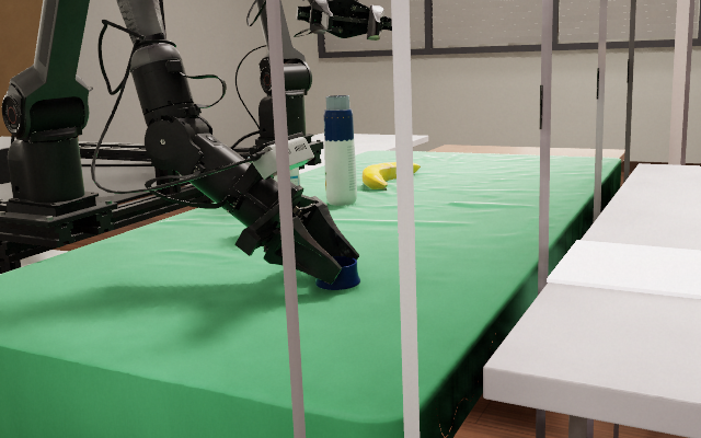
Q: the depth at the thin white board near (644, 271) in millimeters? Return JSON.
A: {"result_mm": 763}
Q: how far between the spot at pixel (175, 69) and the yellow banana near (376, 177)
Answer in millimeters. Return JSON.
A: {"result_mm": 536}
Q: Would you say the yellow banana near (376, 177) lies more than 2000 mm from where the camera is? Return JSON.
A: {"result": false}
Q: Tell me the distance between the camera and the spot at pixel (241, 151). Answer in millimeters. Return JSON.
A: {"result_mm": 1635}
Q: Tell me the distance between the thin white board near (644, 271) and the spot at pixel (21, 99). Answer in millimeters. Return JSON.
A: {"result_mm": 773}
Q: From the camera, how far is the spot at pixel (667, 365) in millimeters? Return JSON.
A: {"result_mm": 554}
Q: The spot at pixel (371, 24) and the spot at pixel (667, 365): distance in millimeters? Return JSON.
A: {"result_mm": 796}
